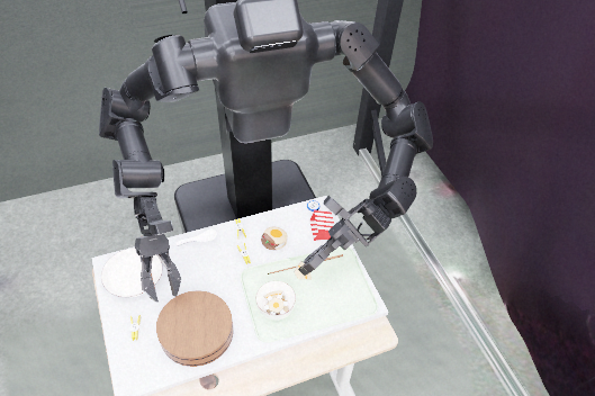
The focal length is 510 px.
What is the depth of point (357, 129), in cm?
275.6
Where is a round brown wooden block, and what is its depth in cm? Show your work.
Pixel: (203, 325)
Edge pixels: (156, 328), (233, 328)
Size in pixels = 233 − 156 = 77 px
Real size ≈ 21.1 cm
Distance = focal length × real size / size in pixels = 510 × 21.1 / 77 = 139.8 cm
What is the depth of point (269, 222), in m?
1.715
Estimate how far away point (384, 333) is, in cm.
149.7
